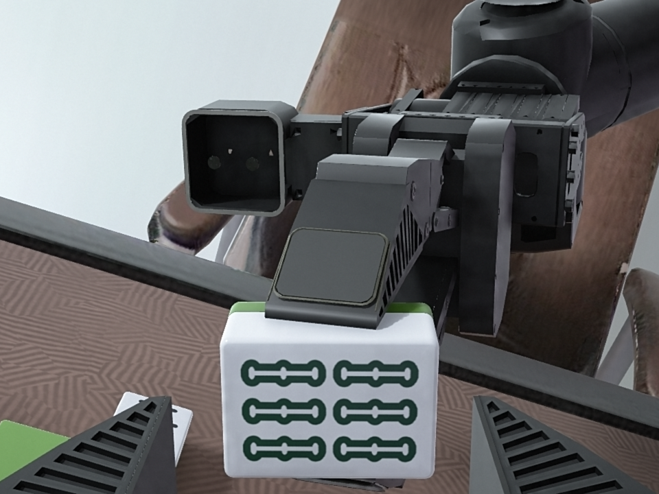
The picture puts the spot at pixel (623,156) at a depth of 49.3 inches.
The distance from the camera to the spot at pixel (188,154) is 16.9 inches.
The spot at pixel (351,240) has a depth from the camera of 9.2 inches.
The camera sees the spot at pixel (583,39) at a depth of 19.8 inches.
